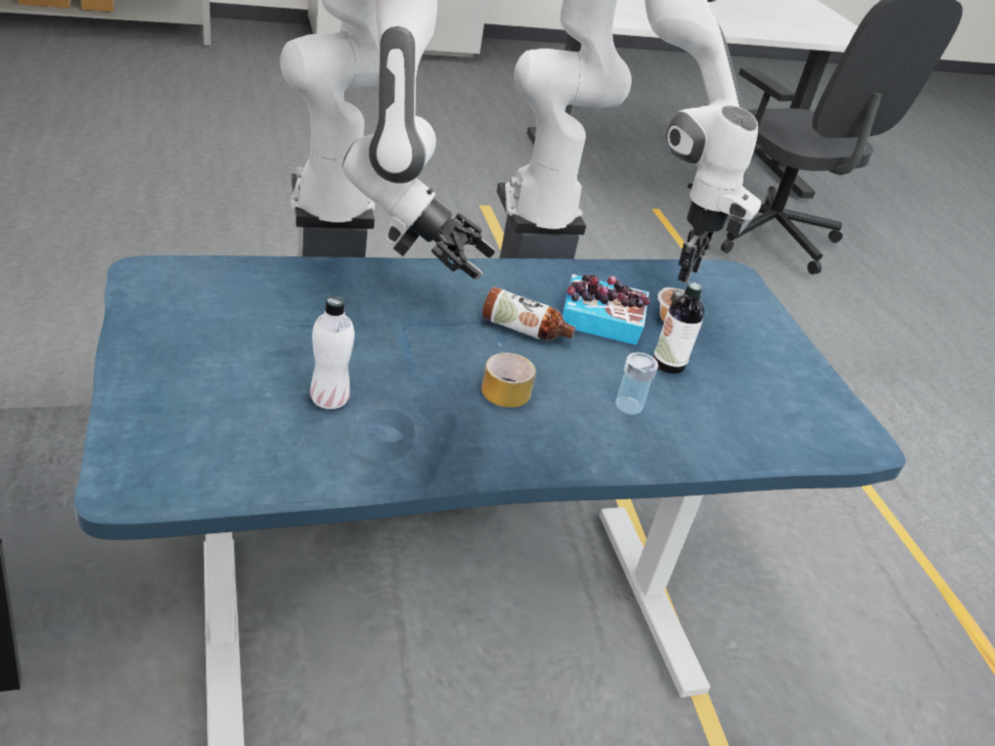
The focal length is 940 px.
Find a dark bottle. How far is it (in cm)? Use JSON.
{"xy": [686, 322], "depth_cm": 175.8}
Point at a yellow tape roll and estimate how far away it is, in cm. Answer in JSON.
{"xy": [501, 367], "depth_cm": 172.3}
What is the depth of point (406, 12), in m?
1.609
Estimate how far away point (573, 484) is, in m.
1.547
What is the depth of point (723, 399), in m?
1.796
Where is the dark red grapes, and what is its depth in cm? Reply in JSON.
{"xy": [594, 282], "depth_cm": 188.6}
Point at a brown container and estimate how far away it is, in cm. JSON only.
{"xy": [535, 317], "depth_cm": 182.0}
